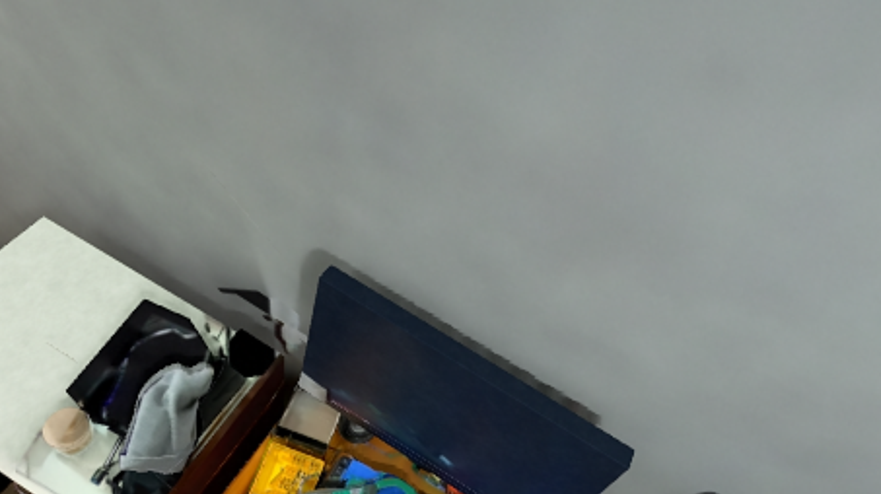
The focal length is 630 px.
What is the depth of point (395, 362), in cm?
98.2
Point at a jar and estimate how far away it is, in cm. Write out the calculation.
Position in the image: (74, 424)
Edges: (57, 410), (78, 452)
Span in the image = sqrt((78 - 57)^2 + (452 - 410)^2) = 47 px
Actual span ≈ 8.2 cm
Distance from the camera = focal length * actual span / span in the image = 630 * 8.2 / 47 = 109.9 cm
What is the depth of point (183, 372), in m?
1.090
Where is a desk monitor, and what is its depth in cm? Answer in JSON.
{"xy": [524, 481], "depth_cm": 100.4}
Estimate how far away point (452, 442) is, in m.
1.040
